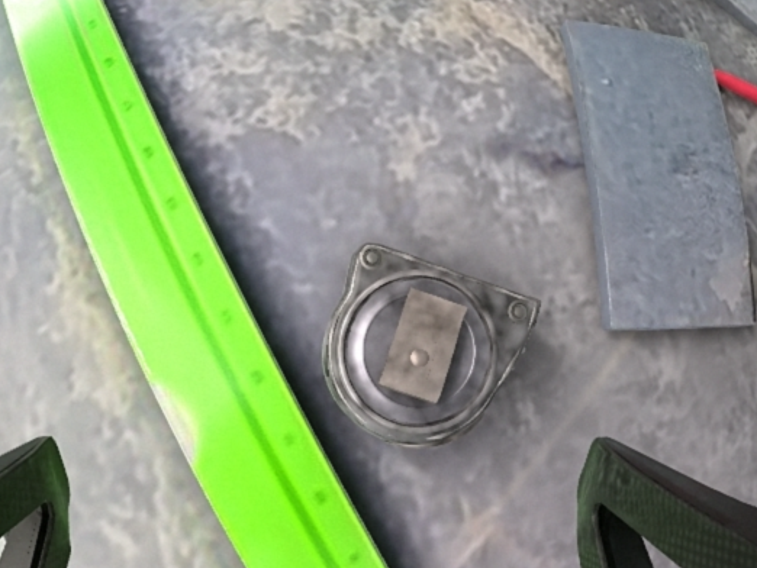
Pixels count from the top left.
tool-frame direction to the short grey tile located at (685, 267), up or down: Down.
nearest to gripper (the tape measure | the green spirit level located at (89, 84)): The tape measure.
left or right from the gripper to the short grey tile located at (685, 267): Right.
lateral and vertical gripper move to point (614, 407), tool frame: Right: 0.13 metres, down: 0.08 metres.
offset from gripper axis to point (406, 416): Right: 0.03 metres, down: 0.05 metres.
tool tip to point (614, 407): 0.19 metres.
